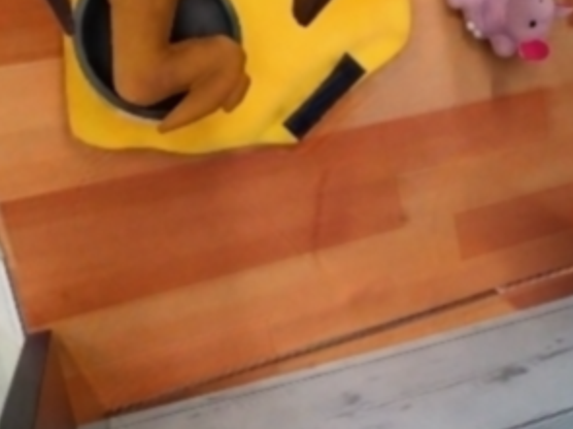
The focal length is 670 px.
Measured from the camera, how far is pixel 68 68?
1.057 ft

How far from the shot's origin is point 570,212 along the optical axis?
40.6cm

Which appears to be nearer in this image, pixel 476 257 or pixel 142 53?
pixel 142 53

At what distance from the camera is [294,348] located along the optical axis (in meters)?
0.368

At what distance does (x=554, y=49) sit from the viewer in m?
0.393

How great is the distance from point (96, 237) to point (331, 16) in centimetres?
16.4

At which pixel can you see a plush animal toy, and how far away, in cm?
[490, 14], 36.0 cm

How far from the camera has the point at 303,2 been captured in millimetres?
230

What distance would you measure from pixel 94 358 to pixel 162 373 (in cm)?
3.4

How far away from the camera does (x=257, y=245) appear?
1.172 feet

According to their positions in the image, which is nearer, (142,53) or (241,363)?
(142,53)

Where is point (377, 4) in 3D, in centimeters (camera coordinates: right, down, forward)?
(4.9, -11.4, 35.6)

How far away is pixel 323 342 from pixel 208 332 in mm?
63

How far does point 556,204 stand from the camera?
1.322ft

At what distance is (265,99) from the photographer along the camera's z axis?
1.140 feet

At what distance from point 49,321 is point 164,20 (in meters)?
0.159

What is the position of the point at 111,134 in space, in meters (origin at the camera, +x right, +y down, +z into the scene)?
(-0.083, -0.038, 0.331)

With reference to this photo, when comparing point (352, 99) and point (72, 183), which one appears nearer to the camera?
point (72, 183)
